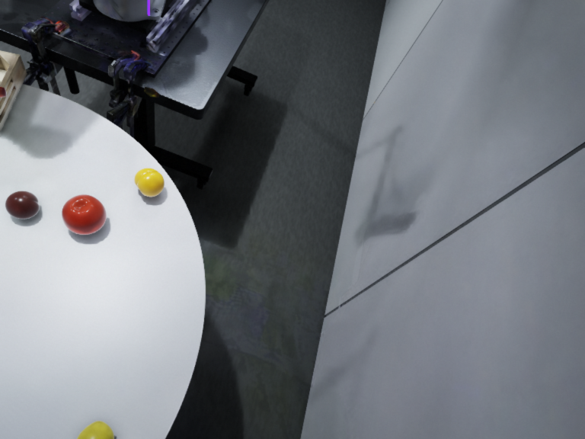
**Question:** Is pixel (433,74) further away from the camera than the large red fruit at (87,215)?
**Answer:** yes

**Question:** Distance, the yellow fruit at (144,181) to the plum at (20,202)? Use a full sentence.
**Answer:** The segment joining the yellow fruit at (144,181) and the plum at (20,202) has a length of 8.5 inches.

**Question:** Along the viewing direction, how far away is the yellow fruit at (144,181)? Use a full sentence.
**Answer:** The camera sees the yellow fruit at (144,181) at a depth of 30.3 inches.

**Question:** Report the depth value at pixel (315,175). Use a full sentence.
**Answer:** Seen from the camera, pixel (315,175) lies at a depth of 76.9 inches.

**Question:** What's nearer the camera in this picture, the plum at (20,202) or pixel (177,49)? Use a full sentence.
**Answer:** In the depth comparison of the plum at (20,202) and pixel (177,49), the closer one is the plum at (20,202).

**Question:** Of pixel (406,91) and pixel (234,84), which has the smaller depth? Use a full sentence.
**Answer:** Between pixel (406,91) and pixel (234,84), the lens is nearest to pixel (406,91).

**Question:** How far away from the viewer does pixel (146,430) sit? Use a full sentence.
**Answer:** By my estimate, pixel (146,430) is 24.6 inches from the camera.

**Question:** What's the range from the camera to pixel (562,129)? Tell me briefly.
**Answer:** Pixel (562,129) sits 26.8 inches from the camera.

